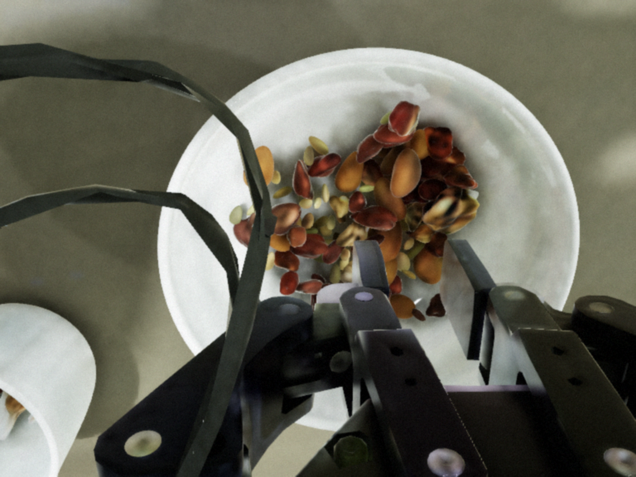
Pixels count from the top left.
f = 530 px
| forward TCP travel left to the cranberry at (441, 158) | 7.1 centimetres |
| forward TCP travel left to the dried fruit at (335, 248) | 7.3 centimetres |
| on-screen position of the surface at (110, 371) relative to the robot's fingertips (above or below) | below |
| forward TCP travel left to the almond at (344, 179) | 7.8 centimetres |
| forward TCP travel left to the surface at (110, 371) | 9.6 centimetres |
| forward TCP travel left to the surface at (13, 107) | 10.1 centimetres |
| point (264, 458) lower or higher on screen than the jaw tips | lower |
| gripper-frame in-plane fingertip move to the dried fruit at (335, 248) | left by 2.0 centimetres, down by 2.5 centimetres |
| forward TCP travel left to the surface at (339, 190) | 8.2 centimetres |
